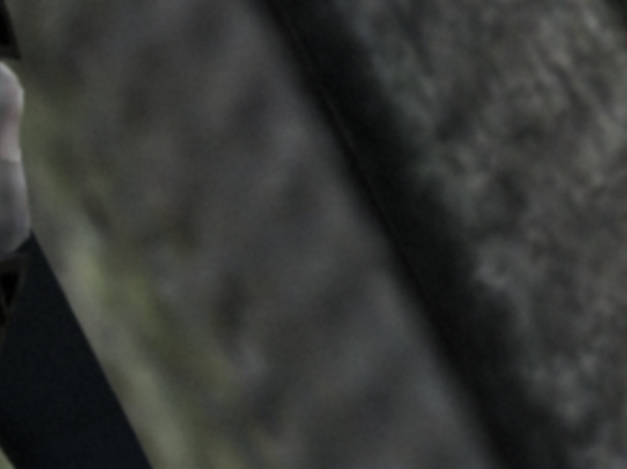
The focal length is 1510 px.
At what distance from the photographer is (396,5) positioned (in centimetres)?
23.6

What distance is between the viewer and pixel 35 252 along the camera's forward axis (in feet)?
0.824

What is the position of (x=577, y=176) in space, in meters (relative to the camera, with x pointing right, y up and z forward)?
(0.041, 0.009, 0.234)

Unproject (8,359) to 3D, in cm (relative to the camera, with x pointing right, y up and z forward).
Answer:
(-4.9, -2.0, 25.3)

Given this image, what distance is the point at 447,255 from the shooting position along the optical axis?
23.7 centimetres

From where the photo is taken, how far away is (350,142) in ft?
0.793

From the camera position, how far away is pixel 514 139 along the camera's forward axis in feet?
0.770

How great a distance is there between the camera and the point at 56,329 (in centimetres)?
25.2

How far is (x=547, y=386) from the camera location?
0.236 metres

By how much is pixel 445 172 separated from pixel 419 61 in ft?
0.059

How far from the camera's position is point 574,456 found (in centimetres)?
23.6

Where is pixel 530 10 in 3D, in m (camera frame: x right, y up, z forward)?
(0.034, 0.035, 0.233)

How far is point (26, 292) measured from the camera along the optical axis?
0.826 feet
